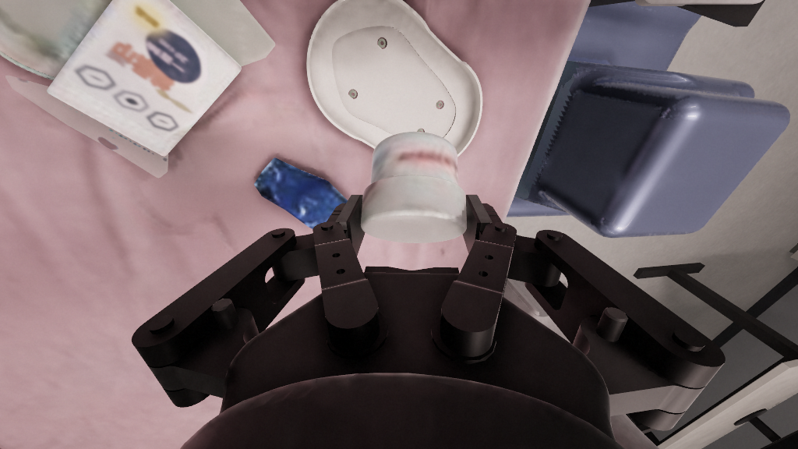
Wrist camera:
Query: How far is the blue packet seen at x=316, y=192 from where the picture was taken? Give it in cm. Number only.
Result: 27.5
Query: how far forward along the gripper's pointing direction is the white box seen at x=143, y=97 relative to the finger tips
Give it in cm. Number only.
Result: 7.5
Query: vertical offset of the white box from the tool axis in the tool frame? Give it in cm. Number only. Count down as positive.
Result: -5.6
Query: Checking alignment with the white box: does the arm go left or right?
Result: left
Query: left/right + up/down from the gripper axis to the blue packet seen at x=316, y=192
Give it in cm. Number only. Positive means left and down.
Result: 9.7, 3.3
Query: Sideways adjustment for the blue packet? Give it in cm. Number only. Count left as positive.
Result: 9.7
